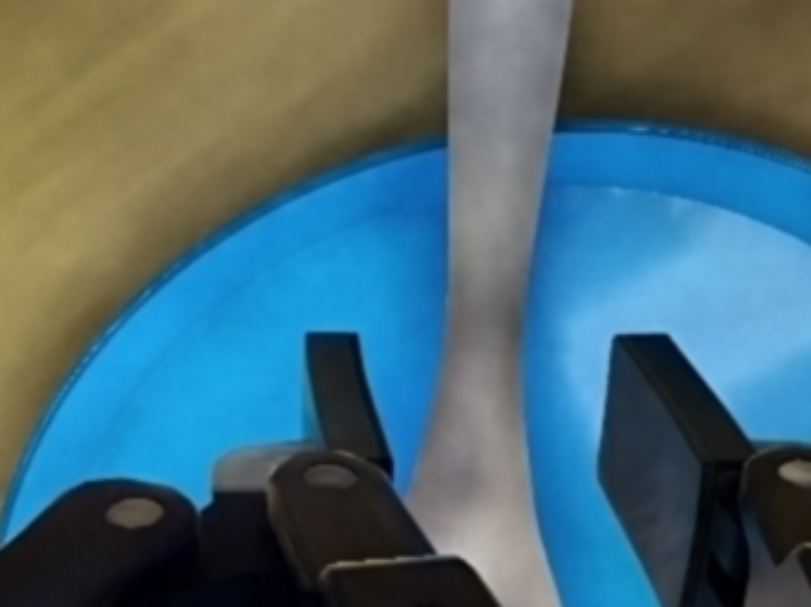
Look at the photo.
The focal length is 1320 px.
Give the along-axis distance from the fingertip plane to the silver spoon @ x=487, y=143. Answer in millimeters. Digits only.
16
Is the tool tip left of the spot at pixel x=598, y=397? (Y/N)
Y.
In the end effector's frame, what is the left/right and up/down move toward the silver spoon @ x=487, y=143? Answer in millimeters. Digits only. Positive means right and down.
[2, -29]
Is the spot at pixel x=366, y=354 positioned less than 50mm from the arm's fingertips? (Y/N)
Y.
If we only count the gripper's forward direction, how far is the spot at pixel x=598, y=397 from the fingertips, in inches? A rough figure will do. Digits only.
1
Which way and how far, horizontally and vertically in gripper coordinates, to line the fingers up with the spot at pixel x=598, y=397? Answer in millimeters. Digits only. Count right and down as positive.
[24, 13]
